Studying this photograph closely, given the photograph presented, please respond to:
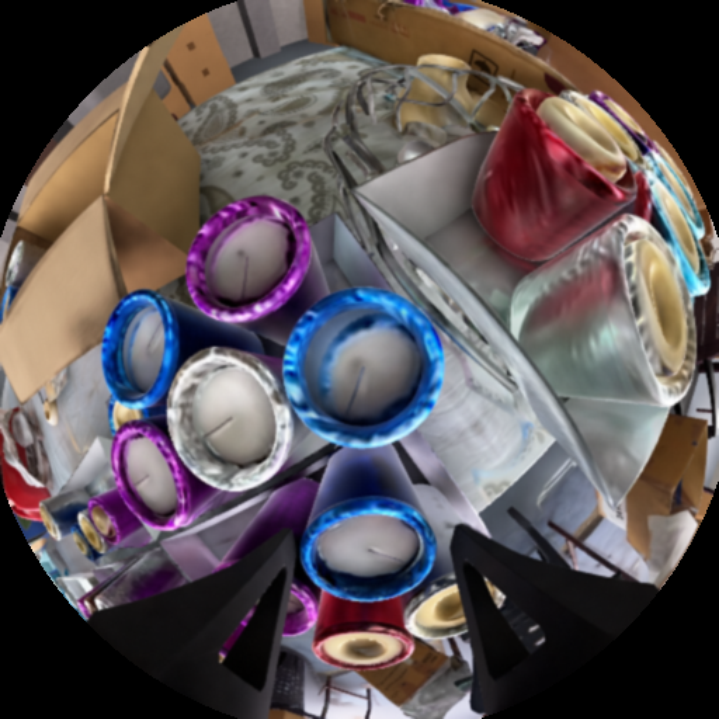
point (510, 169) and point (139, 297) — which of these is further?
point (139, 297)

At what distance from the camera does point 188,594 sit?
3.0 centimetres

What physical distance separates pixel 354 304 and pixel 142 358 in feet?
0.33

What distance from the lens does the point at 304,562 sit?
7.4 centimetres

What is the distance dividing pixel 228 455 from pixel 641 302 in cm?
13.6

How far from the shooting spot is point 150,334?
91 millimetres

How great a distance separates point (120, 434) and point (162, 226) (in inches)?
5.50

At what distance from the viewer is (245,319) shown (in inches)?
3.21

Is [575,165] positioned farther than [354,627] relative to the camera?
No

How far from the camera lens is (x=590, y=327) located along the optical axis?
45mm

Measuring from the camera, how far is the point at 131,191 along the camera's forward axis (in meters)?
0.09

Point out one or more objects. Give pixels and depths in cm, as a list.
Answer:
- grey tray (430, 218): 8.3 cm
- blue candle (371, 527): 8.2 cm
- silver candle (225, 391): 9.0 cm

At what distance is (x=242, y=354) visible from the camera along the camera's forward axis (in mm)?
80

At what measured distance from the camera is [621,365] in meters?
0.04

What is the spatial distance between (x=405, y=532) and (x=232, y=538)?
19.0cm

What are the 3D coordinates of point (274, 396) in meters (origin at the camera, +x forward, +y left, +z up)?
(0.078, 0.026, -0.012)

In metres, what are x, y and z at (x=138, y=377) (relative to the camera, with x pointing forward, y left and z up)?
(0.090, 0.102, -0.008)

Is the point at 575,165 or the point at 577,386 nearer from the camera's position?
the point at 575,165
